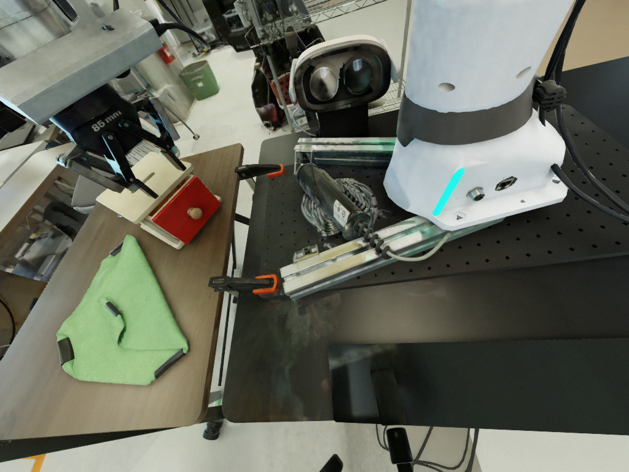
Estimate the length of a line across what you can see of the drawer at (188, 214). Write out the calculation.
Real span ≈ 8.7 cm
Edge pixels: (171, 197), (201, 227)
Apparent span = sqrt((201 - 171)^2 + (227 - 197)^2) = 42 px
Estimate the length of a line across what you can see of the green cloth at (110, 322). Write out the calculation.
Real span ≈ 20.3 cm
Edge pixels: (58, 348), (164, 296)
Apparent span = sqrt((164 - 58)^2 + (348 - 296)^2) = 118 px
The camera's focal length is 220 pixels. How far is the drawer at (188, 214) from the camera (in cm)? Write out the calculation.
Depth = focal length * real span / apparent span = 220 * 8.7 / 42 = 45.6 cm
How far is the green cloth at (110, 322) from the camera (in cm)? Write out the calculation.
Depth = focal length * real span / apparent span = 220 * 20.3 / 118 = 37.8 cm
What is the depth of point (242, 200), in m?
1.545
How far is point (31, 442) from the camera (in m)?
0.389
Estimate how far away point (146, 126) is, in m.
1.220
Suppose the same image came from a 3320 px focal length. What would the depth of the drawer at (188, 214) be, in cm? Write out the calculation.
Depth = focal length * real span / apparent span = 3320 * 8.7 / 42 = 687.7 cm
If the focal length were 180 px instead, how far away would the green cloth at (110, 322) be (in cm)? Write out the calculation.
Depth = focal length * real span / apparent span = 180 * 20.3 / 118 = 31.0 cm
